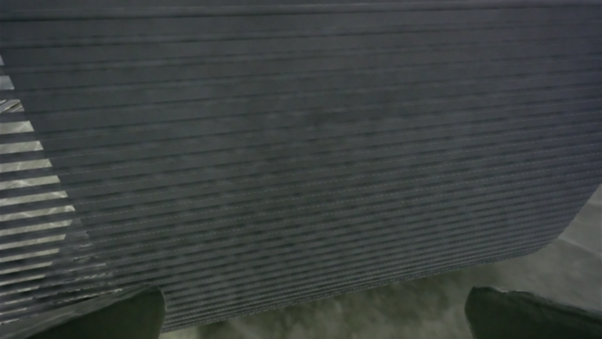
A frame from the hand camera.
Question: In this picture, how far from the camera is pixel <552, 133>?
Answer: 125 mm

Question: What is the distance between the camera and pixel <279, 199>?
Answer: 114 mm

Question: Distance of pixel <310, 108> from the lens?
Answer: 99 mm

